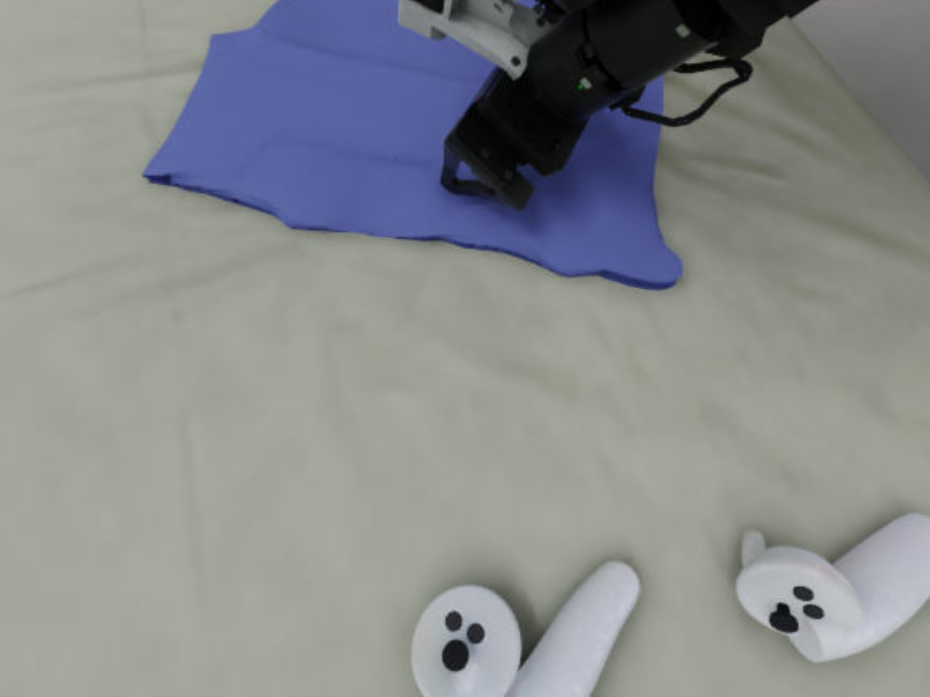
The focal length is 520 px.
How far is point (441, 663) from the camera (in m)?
0.25
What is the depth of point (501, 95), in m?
0.31
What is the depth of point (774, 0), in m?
0.22
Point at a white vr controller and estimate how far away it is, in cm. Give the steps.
Pixel: (447, 658)
Opposite edges: (411, 660), (622, 625)
Size in the image = sqrt((622 - 411)^2 + (660 - 625)^2) = 214 px
True size ≈ 10.7 cm
Depth = focal length * true size / size in the image = 520 * 10.7 / 214 = 26.0 cm
